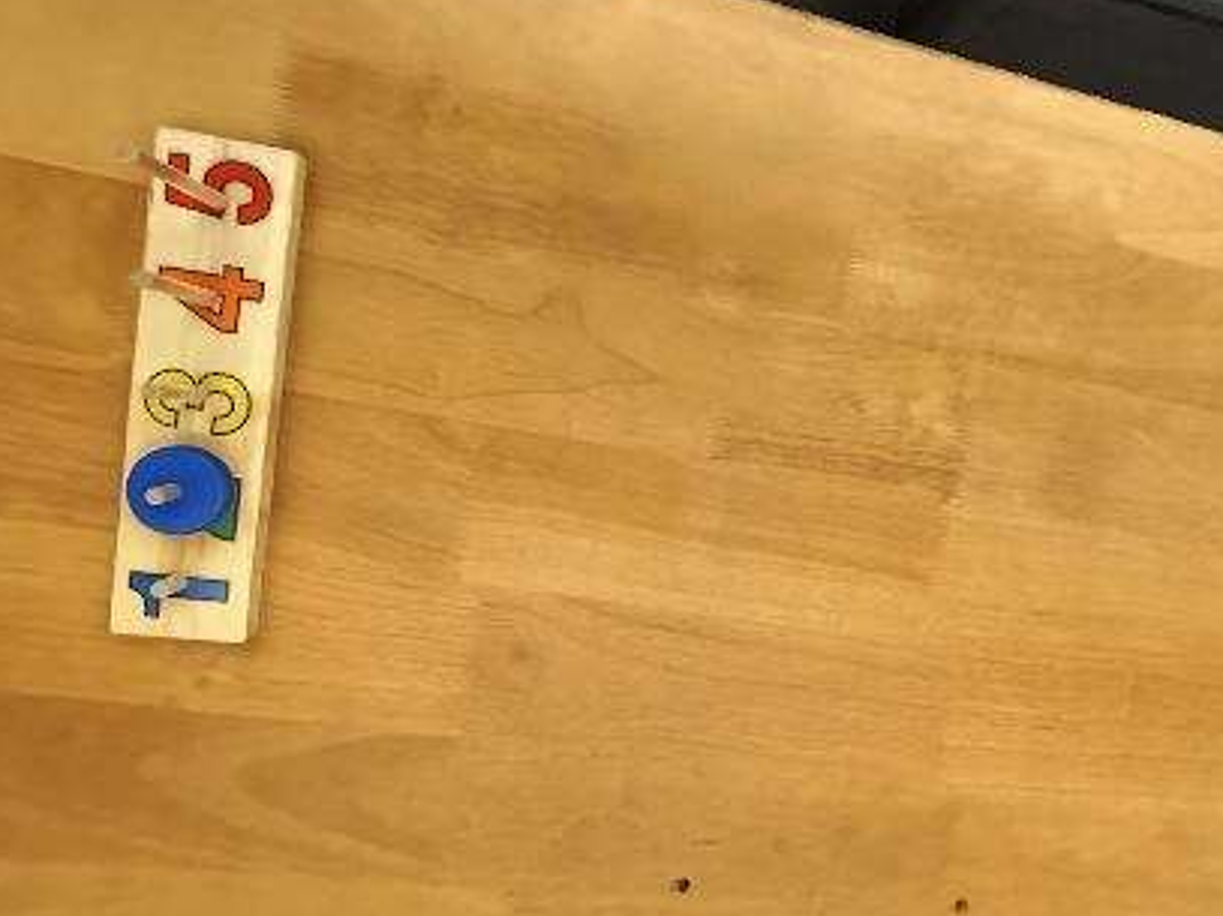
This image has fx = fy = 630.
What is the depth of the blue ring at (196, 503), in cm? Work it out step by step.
Physical size ~ 3.7 cm
Edge pixels: (181, 444), (181, 533)
Apparent size = 533 - 444 = 89 px
Distance from the camera = focal length * physical size / apparent size = 630 * 3.7 / 89 = 26.2 cm
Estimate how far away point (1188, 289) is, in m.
0.344
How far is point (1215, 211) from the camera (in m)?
0.343
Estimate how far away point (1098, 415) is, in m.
0.342
